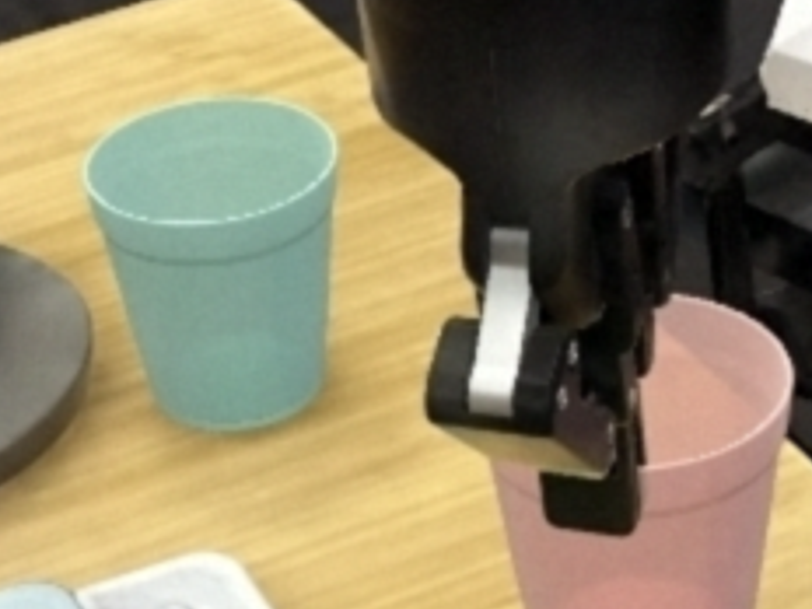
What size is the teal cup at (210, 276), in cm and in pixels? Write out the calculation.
Physical size ≈ 10.4 cm
Opposite edges: (210, 98), (210, 429)
Apparent size = 429 − 98 = 331 px
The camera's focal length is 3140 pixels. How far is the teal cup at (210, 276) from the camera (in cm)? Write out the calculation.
Distance from the camera = focal length × physical size ÷ apparent size = 3140 × 10.4 ÷ 331 = 98.7 cm
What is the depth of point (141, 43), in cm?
119.3
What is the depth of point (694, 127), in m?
1.07
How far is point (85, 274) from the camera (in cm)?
105.6
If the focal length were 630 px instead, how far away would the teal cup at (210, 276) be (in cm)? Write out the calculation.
Distance from the camera = focal length × physical size ÷ apparent size = 630 × 10.4 ÷ 331 = 19.8 cm
